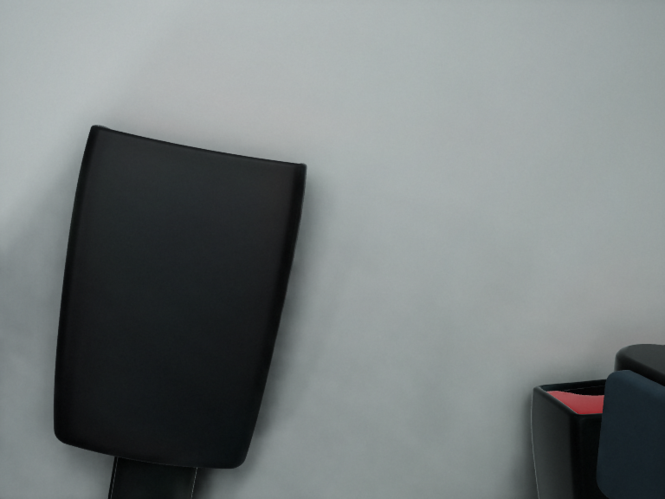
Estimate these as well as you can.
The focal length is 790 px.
point (564, 2) vs the black seat belt buckle located at (183, 392), which is further away
Answer: point (564, 2)
Based on this photo, what's the distance between point (380, 118) and the black seat belt buckle located at (183, 392)?
Answer: 8.7 cm
Could you figure out which of point (247, 221) and point (300, 87) is farther away?
Answer: point (300, 87)
What distance separates point (429, 445) from the camera?
Answer: 21.1 cm
what depth is point (403, 174) at
Answer: 21.1 cm
depth from camera for point (176, 496)
Answer: 19.7 cm
